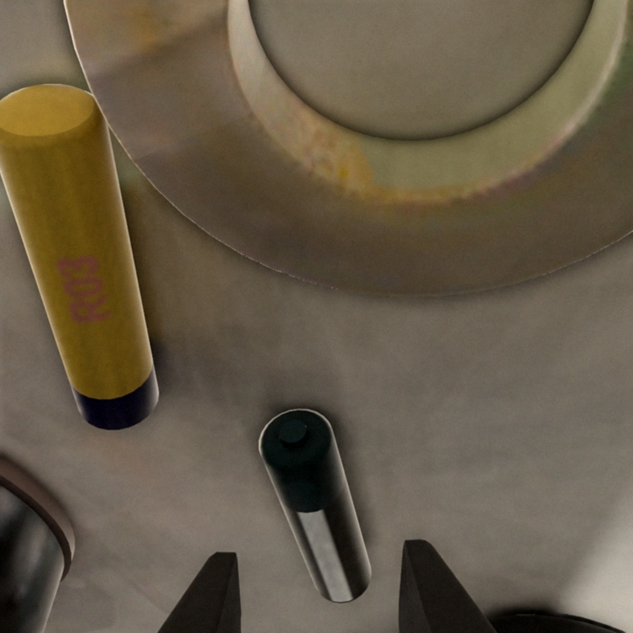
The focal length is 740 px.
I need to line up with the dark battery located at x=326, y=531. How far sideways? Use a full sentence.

Relative to the jaws, the side-to-side position of the dark battery located at x=326, y=531 is 0.1 centimeters to the right.

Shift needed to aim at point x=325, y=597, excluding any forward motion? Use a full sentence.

The end effector points straight at point x=325, y=597 after shifting 0.1 centimeters to the right and 2.1 centimeters down.

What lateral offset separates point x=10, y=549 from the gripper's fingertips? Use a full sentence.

Laterally, point x=10, y=549 lies away from the gripper tips by 4.6 centimeters to the left.

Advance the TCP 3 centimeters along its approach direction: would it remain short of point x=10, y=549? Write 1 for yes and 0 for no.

0

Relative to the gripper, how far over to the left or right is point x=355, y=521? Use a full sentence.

To be in line with point x=355, y=521, the fingertips should slide 0.5 centimeters to the right.

